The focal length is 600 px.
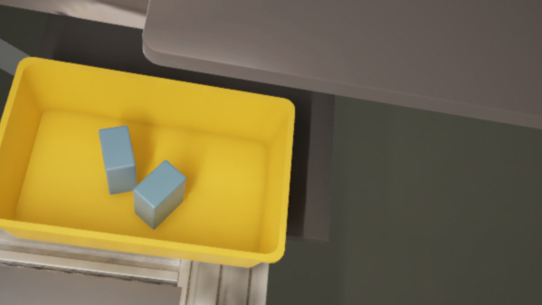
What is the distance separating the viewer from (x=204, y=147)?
65.3 cm

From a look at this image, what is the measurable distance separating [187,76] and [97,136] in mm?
125

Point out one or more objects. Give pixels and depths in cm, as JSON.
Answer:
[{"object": "yellow tub", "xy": [219, 145], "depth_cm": 65.7}, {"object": "blue block", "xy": [113, 138], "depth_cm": 56.8}]

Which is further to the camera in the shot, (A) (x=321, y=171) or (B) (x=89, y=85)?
(A) (x=321, y=171)

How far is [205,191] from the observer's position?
2.071ft

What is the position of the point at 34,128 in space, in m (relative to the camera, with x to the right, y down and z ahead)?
(-0.242, -0.024, 0.618)

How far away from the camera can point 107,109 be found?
63.8 cm

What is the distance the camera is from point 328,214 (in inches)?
25.53

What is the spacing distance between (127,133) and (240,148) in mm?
135

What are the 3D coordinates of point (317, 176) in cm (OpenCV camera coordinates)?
(5.1, 2.6, 66.6)

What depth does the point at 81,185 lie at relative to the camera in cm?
61.0

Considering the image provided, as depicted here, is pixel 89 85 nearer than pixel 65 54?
Yes

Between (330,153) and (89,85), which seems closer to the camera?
(89,85)

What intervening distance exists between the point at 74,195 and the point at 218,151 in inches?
6.10

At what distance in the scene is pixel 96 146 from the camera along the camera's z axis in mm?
631

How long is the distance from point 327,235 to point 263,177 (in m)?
0.09

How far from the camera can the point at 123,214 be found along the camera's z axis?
60.5 centimetres

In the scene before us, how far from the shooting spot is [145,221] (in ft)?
1.96
